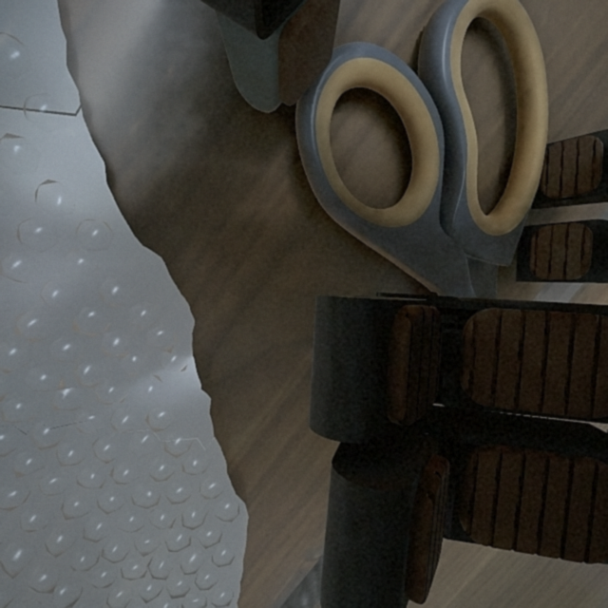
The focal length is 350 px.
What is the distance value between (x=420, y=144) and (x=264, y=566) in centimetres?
17.5

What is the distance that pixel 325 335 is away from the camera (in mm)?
48

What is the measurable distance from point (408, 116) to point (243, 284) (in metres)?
0.069

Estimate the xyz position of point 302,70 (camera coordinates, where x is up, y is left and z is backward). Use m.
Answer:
(0.051, 0.000, -0.076)

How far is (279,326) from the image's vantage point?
0.391ft

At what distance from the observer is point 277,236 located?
0.110 meters

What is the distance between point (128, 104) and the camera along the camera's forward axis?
0.292ft

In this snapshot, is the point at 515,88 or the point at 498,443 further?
the point at 515,88

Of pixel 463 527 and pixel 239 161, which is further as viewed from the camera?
pixel 239 161

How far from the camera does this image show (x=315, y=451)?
14.0cm

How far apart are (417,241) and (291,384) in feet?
0.216

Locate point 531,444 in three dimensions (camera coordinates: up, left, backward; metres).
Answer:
(-0.025, -0.040, -0.062)

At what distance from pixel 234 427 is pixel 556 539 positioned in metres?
0.096

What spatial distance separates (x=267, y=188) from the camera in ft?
0.344

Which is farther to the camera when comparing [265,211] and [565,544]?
[265,211]

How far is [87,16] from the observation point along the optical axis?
0.082 meters

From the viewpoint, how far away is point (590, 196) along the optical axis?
0.356 ft

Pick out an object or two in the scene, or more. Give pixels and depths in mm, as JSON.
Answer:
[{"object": "scissors", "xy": [432, 217], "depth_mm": 107}]
